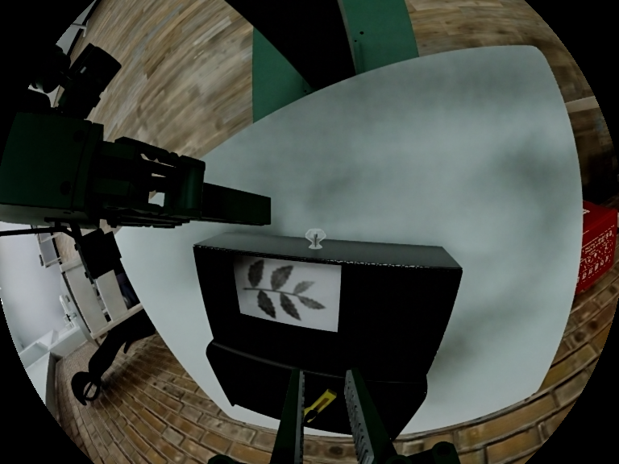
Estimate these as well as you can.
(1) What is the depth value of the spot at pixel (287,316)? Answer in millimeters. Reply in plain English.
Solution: I'd estimate 235 millimeters.
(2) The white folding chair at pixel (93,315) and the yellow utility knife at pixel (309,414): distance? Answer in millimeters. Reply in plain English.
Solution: approx 1005 millimeters
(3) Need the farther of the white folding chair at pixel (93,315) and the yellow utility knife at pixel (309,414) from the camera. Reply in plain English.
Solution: The white folding chair, by depth.
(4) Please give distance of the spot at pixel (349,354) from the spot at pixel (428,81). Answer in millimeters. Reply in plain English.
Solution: I get 291 millimeters.
